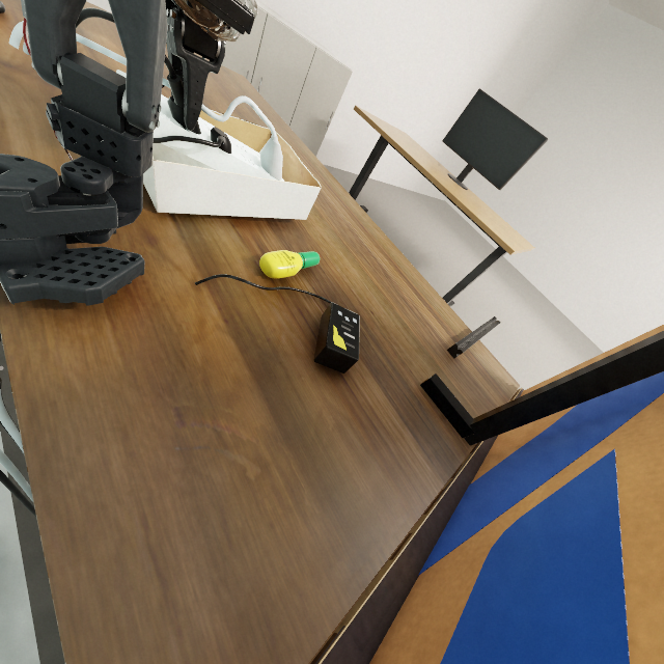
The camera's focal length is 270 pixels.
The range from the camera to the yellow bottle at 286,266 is 35.7 centimeters.
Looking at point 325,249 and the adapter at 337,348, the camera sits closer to the adapter at 337,348.
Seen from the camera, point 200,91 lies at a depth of 29.3 centimeters.
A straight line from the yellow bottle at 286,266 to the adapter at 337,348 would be 13.6 centimeters long.
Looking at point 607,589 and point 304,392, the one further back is point 304,392.
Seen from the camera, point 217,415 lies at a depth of 22.9 centimeters.
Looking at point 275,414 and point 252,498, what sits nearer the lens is point 252,498.
